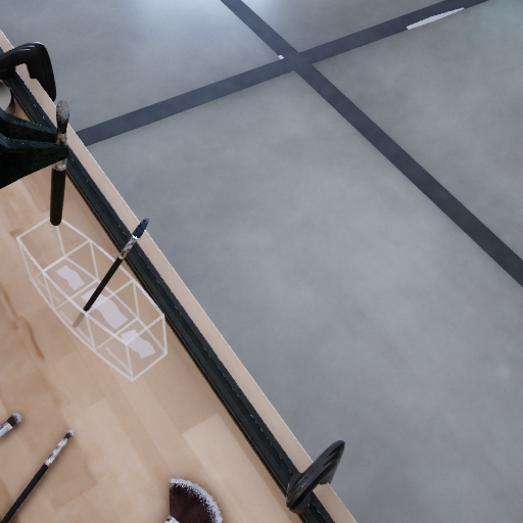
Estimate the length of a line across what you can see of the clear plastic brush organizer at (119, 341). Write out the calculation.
Physical size ≈ 19.6 cm
Edge pixels: (27, 229), (159, 361)
Size in pixels = √((159 - 27)² + (361 - 229)²) = 187 px
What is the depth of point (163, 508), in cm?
64.7
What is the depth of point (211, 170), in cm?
195.0
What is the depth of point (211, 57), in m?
2.251
